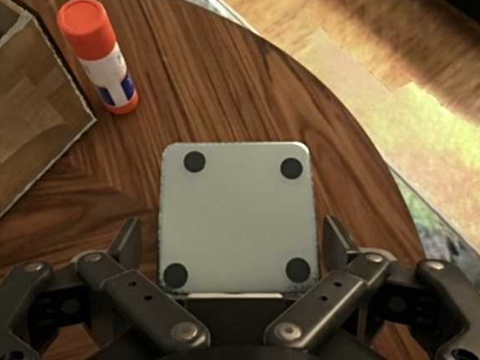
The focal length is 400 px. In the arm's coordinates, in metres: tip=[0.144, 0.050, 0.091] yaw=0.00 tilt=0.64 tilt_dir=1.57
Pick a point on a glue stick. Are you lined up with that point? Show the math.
Glue stick: at (119, 93)
Spot straight below the gripper: (229, 250)
Gap right in the image ≈ -0.080 m
Gap up in the image ≈ 0.107 m
Image right, in the arm's axes = (cos(yaw), sin(yaw)) = (cos(0.00), sin(0.00)) = (1.000, 0.000)
Image up, in the arm's axes = (-sin(yaw), cos(yaw)) = (0.000, 1.000)
Move = gap right * image right + gap up * image up = -0.080 * (1.000, 0.000) + 0.107 * (0.000, 1.000) = (-0.080, 0.107) m
New position = tip + move = (0.144, 0.050) + (-0.080, 0.107) = (0.064, 0.157) m
Distance to move = sqrt((-0.080)^2 + 0.107^2) = 0.134 m
Lined up (within 0.02 m)? 0.134 >= 0.02, so no
